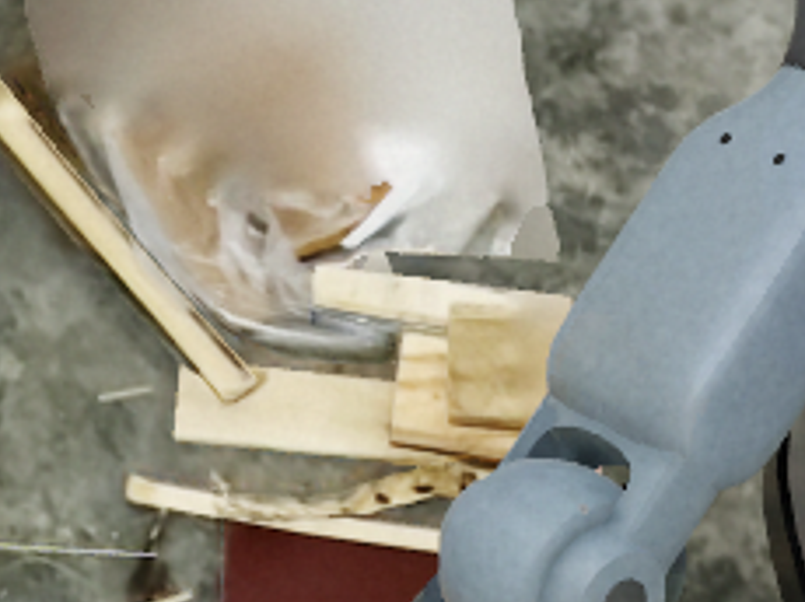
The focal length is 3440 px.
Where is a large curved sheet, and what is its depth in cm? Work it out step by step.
Location: (222, 110)
Edges: (52, 111), (545, 170)
Span in the image = √((545 − 52)² + (170 − 111)²) = 497 px
Physical span ≈ 28.1 cm
Depth = focal length × physical span / span in the image = 3440 × 28.1 / 497 = 194.5 cm
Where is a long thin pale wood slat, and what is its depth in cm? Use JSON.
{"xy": [418, 540], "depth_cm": 184.8}
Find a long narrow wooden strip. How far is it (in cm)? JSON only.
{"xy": [120, 264], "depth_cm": 189.9}
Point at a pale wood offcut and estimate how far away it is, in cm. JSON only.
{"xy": [400, 313], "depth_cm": 189.0}
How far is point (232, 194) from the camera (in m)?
1.89
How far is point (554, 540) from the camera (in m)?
1.49
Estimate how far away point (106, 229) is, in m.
1.91
